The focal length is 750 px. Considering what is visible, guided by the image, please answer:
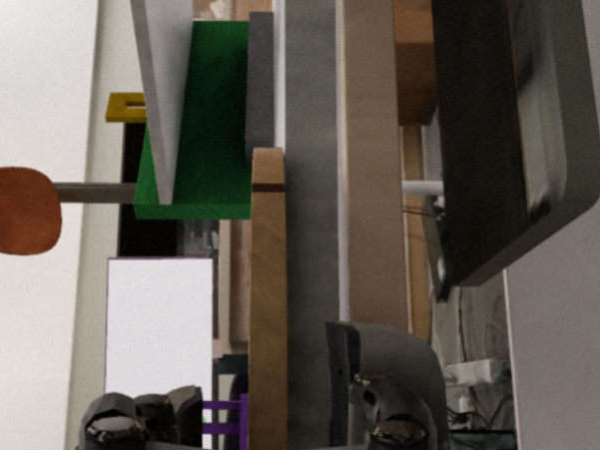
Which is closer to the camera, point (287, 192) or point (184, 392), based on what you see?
point (184, 392)

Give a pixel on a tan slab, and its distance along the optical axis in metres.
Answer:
(268, 406), 0.191 metres

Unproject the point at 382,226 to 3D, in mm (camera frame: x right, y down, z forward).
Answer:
(24, 0, 223)

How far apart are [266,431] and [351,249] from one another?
59 millimetres

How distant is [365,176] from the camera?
0.23 meters

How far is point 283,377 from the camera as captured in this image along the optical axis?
192 millimetres

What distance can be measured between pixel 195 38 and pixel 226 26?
32mm

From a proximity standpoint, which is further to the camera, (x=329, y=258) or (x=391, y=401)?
(x=329, y=258)

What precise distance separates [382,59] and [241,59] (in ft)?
1.30

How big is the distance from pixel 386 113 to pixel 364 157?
0.64 inches

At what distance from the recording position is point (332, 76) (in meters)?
0.26

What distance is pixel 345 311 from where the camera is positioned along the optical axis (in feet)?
0.75

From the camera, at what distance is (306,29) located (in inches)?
10.26

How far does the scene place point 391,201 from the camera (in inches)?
8.88

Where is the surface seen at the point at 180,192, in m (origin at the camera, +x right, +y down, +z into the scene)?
(-0.082, -0.022, 0.517)

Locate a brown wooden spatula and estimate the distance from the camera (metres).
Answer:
[19,204], 0.622 metres

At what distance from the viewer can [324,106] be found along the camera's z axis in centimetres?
25.2

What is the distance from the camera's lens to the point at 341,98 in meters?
0.25
